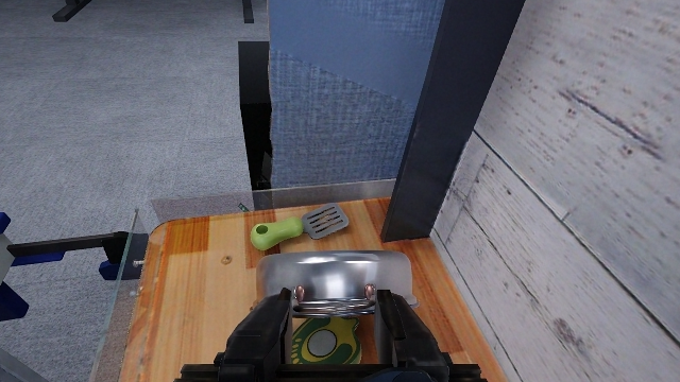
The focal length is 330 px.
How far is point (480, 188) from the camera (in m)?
0.24
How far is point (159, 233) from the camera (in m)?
0.30
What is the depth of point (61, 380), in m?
0.67
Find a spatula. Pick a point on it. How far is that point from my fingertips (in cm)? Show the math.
Where the fingertips would meet: at (334, 311), depth ≈ 15.0 cm
Spatula: at (261, 240), depth ≈ 28.2 cm
Ahead = object depth - fingertip depth = 28.2 - 15.0 = 13.2 cm
Right of the fingertips ≈ -6.4 cm
Down from the fingertips ≈ -1.3 cm
Distance = sqrt(ahead^2 + right^2 + down^2) = sqrt(13.2^2 + (-6.4)^2 + (-1.3)^2) = 14.7 cm
